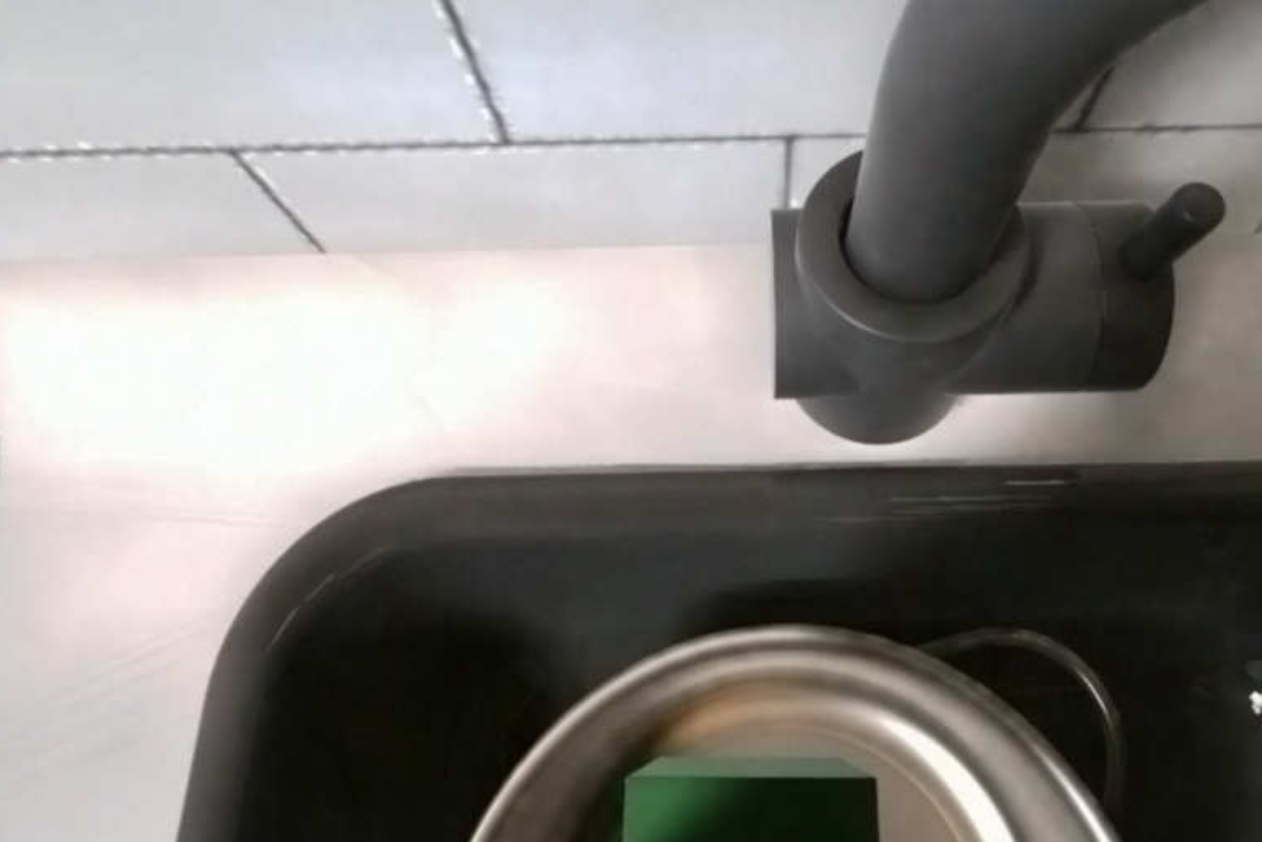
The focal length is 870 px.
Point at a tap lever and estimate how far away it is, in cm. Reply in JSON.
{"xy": [1147, 271], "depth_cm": 12.9}
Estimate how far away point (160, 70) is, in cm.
13.4
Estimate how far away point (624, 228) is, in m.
0.177
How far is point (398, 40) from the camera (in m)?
0.128
